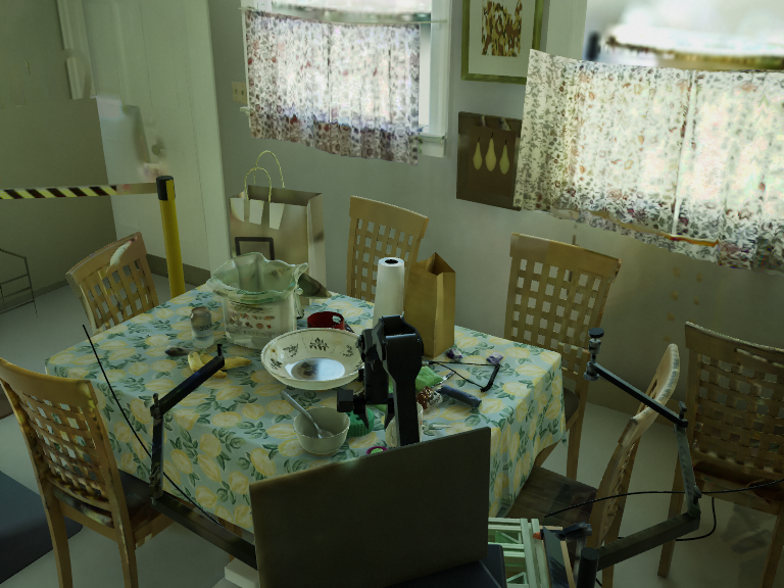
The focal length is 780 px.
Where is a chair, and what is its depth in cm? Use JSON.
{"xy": [526, 248], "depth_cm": 287.5}
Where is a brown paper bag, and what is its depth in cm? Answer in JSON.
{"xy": [434, 291], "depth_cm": 232.9}
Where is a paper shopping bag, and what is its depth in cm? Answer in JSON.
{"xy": [293, 237], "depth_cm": 269.9}
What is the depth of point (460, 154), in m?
3.492
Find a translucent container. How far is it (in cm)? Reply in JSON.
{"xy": [252, 309], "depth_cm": 240.2}
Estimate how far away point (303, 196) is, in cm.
280.9
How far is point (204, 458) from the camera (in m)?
2.124
